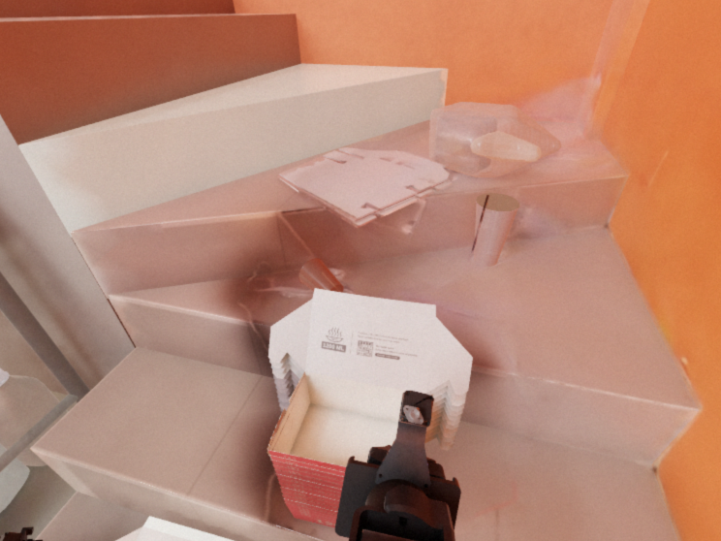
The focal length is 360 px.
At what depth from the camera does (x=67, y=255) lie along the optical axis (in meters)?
0.738

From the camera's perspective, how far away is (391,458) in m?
0.311

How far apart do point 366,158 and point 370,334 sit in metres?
0.586

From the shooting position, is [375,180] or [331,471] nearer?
[331,471]

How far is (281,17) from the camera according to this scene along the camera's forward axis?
4.099ft

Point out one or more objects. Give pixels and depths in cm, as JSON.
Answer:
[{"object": "translucent container", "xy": [485, 141], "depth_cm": 68.9}, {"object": "cup", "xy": [491, 224], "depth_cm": 74.5}]

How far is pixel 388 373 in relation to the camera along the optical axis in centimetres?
50.4

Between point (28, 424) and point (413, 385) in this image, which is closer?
point (413, 385)

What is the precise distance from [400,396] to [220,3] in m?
1.497

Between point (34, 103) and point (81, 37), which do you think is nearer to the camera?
point (34, 103)

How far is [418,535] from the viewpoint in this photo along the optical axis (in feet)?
0.862

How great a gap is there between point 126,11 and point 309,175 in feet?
2.291

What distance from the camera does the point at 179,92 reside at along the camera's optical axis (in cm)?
88.7

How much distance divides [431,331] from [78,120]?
2.389 feet

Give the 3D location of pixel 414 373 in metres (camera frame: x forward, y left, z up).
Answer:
(0.497, -0.079, -0.145)

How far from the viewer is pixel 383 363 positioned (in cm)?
50.5

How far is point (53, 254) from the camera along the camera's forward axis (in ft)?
2.459

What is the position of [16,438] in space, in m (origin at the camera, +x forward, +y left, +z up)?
(0.915, 0.818, -0.406)
